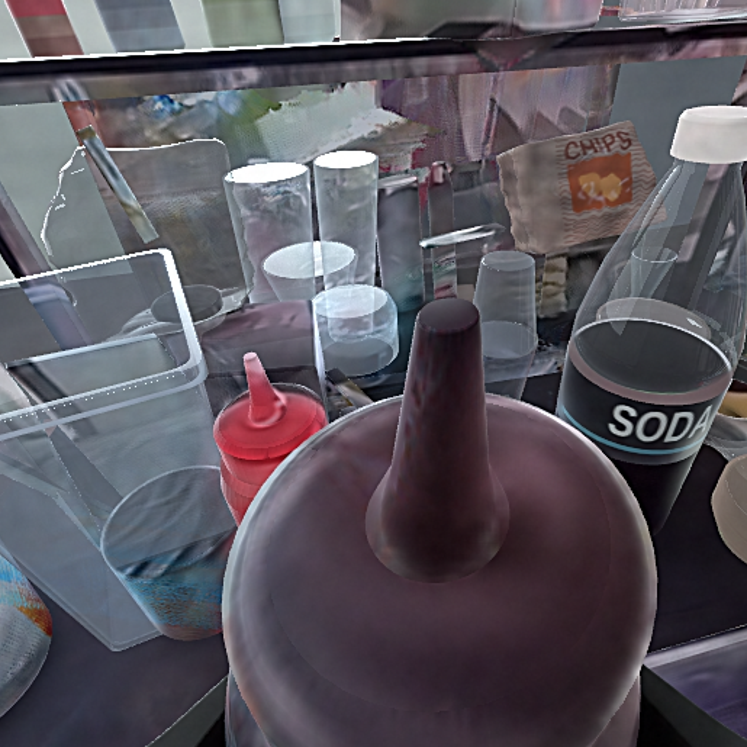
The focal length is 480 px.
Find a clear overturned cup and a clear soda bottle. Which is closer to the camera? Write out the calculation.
Clear overturned cup: at (506, 295), depth ≈ 37.7 cm
Clear soda bottle: at (683, 248), depth ≈ 22.5 cm
Comparison: 22.5 < 37.7
Closer to the camera: clear soda bottle
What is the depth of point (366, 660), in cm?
4.9
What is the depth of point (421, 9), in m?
0.31
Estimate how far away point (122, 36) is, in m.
0.37
